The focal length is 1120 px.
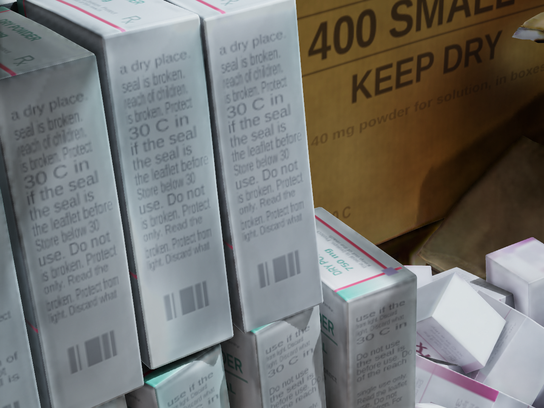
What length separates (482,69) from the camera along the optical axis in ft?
4.211

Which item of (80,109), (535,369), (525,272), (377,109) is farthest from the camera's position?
(377,109)

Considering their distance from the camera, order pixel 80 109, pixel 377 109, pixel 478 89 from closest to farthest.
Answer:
1. pixel 80 109
2. pixel 377 109
3. pixel 478 89

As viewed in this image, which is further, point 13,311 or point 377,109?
point 377,109

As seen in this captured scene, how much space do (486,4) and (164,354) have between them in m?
0.967

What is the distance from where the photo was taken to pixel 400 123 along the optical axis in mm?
1245

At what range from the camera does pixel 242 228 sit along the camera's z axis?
35.6cm

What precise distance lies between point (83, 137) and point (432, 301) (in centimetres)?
75.9

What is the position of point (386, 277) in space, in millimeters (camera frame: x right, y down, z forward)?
(41, 26, 400)

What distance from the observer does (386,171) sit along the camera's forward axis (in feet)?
4.145

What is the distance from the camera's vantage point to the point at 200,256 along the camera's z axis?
352 mm

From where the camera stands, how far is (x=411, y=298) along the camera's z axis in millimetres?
404

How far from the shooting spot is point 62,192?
31.4cm

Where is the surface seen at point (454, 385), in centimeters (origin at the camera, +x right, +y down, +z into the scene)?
(15.6, 15.6, 96.0)

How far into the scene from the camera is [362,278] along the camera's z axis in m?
0.401

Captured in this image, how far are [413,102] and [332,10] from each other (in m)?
0.173

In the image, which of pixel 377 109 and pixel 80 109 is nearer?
pixel 80 109

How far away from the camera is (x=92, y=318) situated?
0.334m

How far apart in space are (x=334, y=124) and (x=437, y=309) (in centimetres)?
26.3

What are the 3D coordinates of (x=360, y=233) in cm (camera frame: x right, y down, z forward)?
(10.1, 3.3, 128.0)

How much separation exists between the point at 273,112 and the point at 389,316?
9.8cm

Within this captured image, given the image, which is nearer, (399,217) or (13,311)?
(13,311)

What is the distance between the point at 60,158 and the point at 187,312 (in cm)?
7.3
